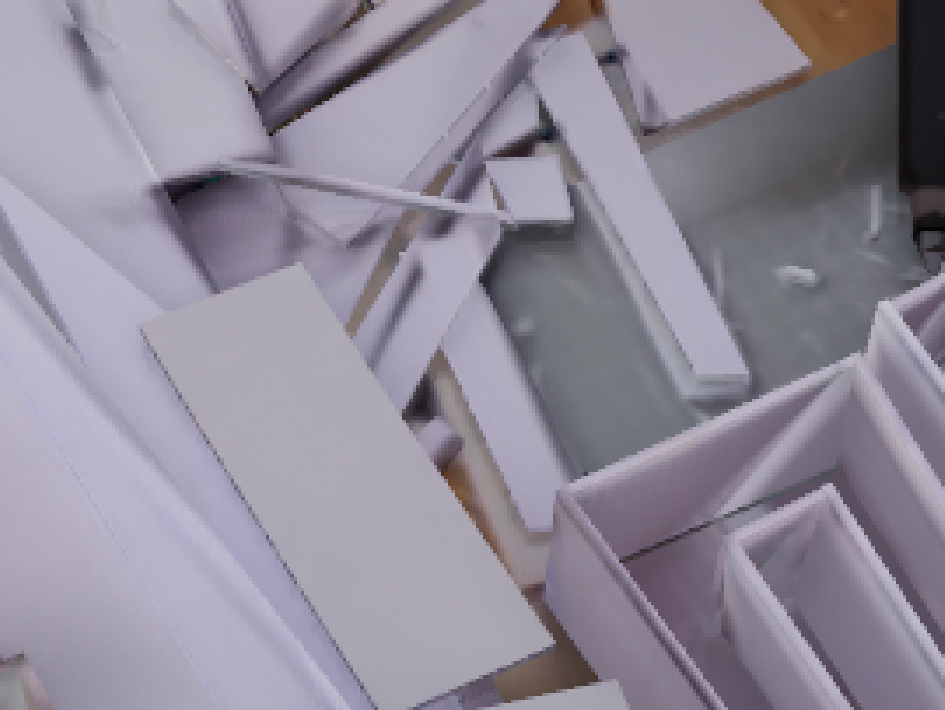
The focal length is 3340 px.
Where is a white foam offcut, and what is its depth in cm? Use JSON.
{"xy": [453, 243], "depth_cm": 98.4}
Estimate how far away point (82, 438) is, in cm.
91.7
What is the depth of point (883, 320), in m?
0.908
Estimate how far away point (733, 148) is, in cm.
100.9
